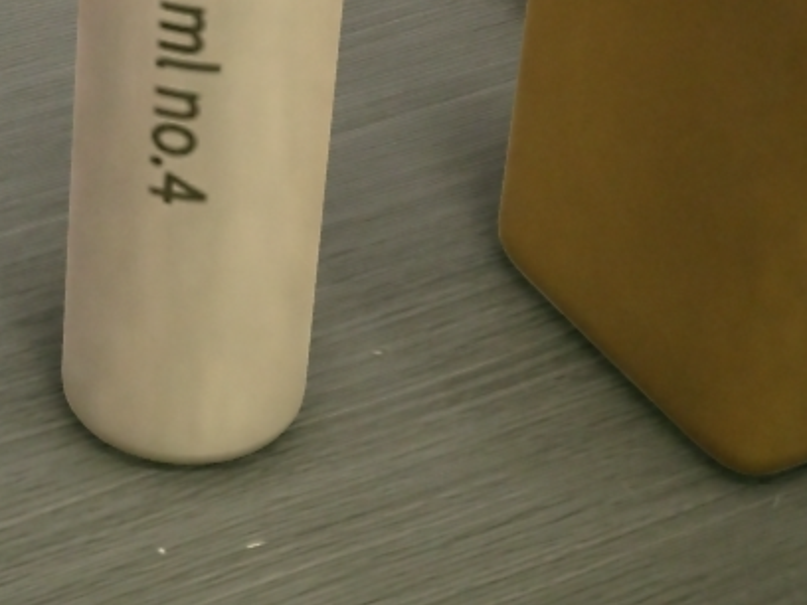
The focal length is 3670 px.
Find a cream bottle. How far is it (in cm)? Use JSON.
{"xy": [250, 70], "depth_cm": 79.9}
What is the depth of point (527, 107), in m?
0.905
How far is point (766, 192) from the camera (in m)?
0.825
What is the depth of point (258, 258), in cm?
83.3
